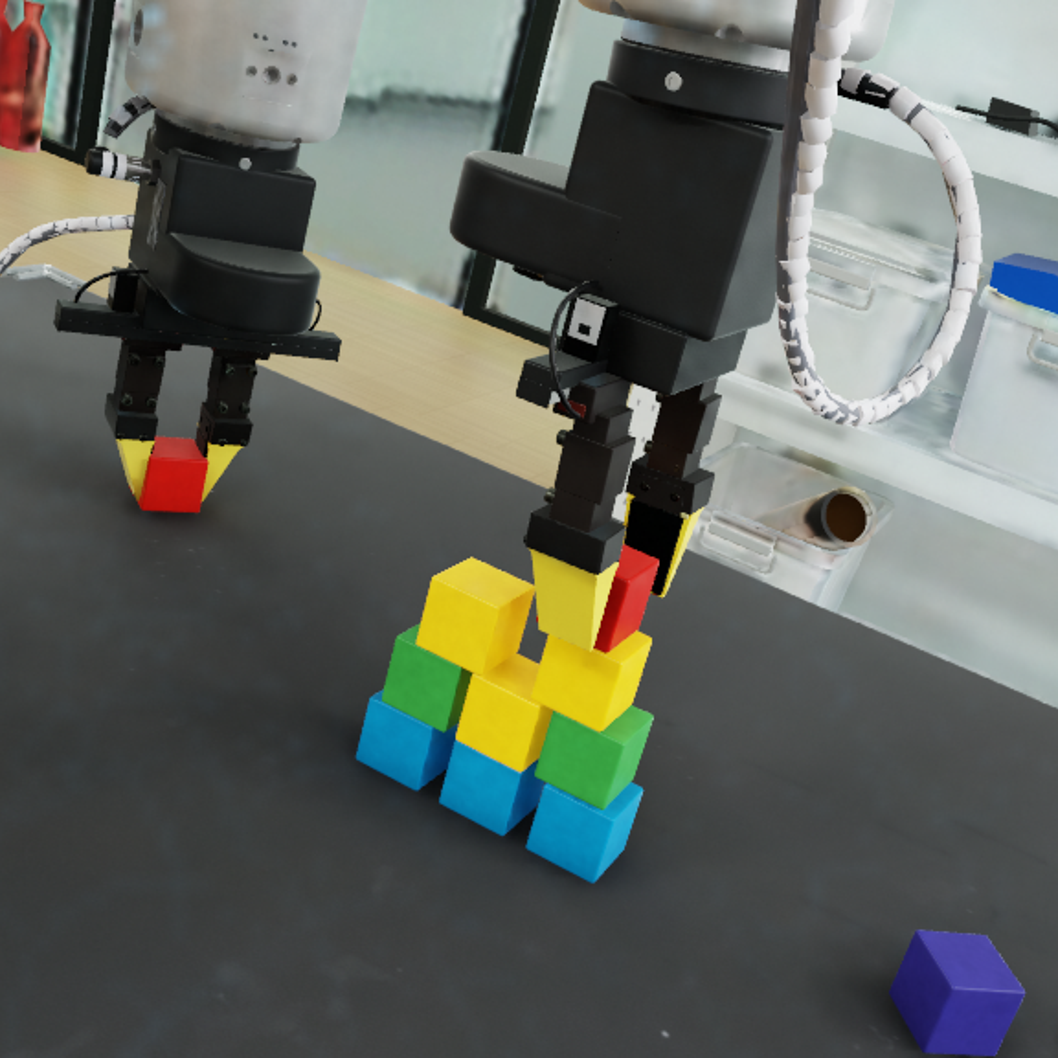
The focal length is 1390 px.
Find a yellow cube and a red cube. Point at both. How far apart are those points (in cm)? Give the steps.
Yellow cube: pixel (495, 618), depth ≈ 50.9 cm
Red cube: pixel (184, 487), depth ≈ 71.1 cm
Difference across the image ≈ 17.9 cm
Depth difference = 71.1 - 50.9 = 20.2 cm
Total distance = sqrt(difference across the image^2 + depth difference^2) = sqrt(17.9^2 + 20.2^2) = 27.0 cm
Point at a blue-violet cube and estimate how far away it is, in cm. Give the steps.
Location: (950, 983)
Opposite edges: (890, 989), (1022, 999)
Size in pixels = sqrt((1022 - 890)^2 + (999 - 989)^2) = 132 px
True size ≈ 4.7 cm
Distance = focal length * true size / size in pixels = 1390 * 4.7 / 132 = 49.5 cm
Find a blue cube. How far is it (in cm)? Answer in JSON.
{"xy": [557, 836], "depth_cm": 52.1}
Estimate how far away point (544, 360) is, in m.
0.42
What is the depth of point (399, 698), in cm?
53.7
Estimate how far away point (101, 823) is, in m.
0.48
